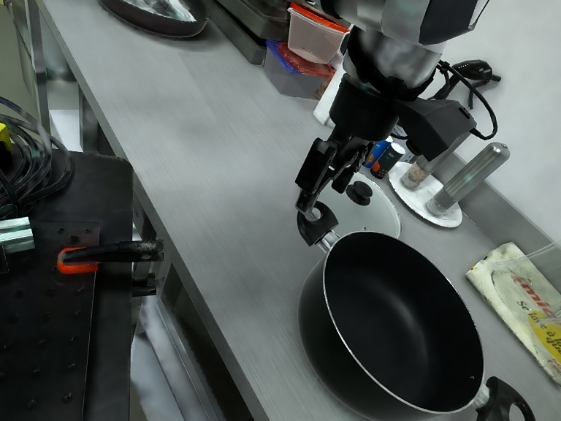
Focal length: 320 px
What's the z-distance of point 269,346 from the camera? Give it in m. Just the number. 0.423
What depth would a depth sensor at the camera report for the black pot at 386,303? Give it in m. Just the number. 0.551
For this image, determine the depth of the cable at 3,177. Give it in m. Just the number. 0.324
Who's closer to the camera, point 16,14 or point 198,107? point 198,107
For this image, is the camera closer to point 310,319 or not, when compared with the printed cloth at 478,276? yes
